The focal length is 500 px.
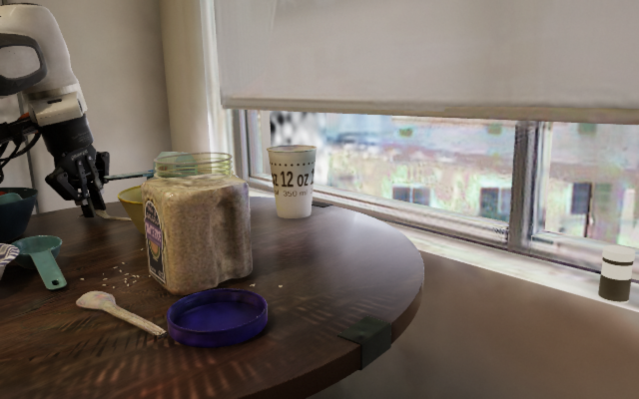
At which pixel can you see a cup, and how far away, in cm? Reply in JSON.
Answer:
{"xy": [291, 186], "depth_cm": 87.0}

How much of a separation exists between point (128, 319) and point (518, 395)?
0.982 meters

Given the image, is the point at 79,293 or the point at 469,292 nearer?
the point at 79,293

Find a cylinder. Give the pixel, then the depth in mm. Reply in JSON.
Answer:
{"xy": [612, 276], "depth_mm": 961}

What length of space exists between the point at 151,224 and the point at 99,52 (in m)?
1.745

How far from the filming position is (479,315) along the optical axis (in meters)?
1.202

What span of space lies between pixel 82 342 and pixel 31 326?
0.075 meters

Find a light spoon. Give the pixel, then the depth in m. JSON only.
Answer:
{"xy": [99, 299], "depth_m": 0.542}

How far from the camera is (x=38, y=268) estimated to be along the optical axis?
61.4cm

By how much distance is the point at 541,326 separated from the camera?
108.7 centimetres

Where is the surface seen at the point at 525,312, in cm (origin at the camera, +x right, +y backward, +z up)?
(45.6, -111.0, -25.1)

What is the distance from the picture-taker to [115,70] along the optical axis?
2.104m

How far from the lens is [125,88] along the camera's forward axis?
214.3 centimetres

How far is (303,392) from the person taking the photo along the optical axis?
416mm

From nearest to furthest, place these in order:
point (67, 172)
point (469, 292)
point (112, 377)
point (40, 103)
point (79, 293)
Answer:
point (112, 377)
point (79, 293)
point (40, 103)
point (67, 172)
point (469, 292)

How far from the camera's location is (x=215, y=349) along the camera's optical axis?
0.454 m

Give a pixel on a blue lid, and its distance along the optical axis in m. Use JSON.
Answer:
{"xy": [218, 325], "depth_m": 0.493}

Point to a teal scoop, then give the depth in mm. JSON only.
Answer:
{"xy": [47, 267], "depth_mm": 618}

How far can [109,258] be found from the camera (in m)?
0.700

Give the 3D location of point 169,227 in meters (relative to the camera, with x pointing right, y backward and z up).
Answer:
(-0.164, -0.547, -0.031)

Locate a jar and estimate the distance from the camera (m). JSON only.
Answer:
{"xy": [194, 206], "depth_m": 0.553}

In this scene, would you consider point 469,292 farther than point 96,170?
Yes

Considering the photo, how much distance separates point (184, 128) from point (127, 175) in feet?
4.897
